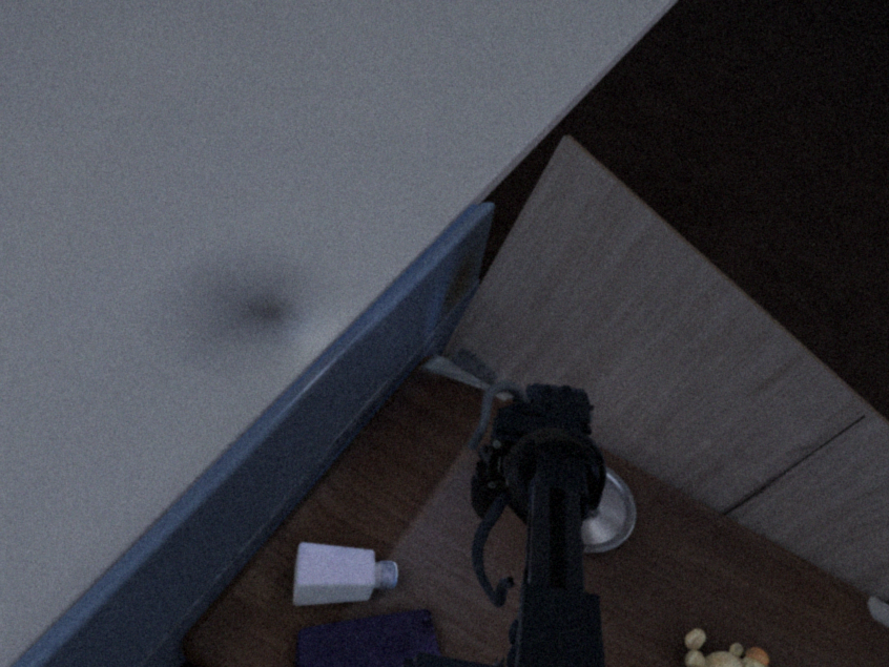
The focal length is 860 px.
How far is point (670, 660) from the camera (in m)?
0.689
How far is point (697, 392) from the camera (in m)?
0.728
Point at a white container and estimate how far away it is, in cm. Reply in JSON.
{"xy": [337, 584], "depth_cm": 63.3}
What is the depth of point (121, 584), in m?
0.503
